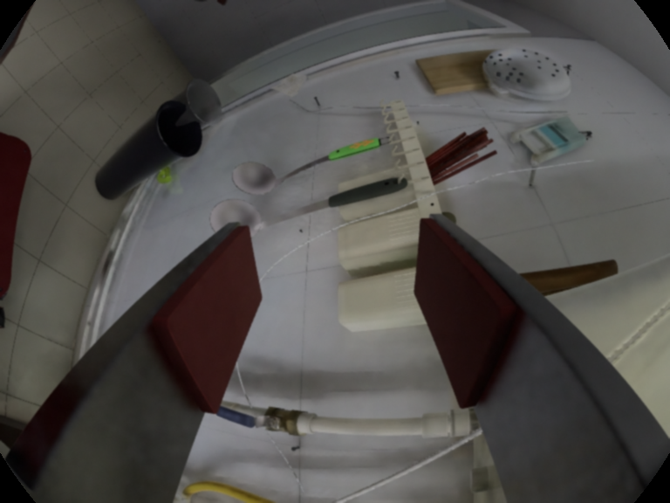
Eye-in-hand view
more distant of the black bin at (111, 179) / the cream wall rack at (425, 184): The black bin
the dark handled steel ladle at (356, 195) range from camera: 40.7 cm
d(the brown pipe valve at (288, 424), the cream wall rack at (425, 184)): 37.9 cm
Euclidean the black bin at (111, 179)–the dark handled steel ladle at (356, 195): 123.4 cm
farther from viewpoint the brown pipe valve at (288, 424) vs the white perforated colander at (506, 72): The white perforated colander
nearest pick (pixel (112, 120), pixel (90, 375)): Pixel (90, 375)
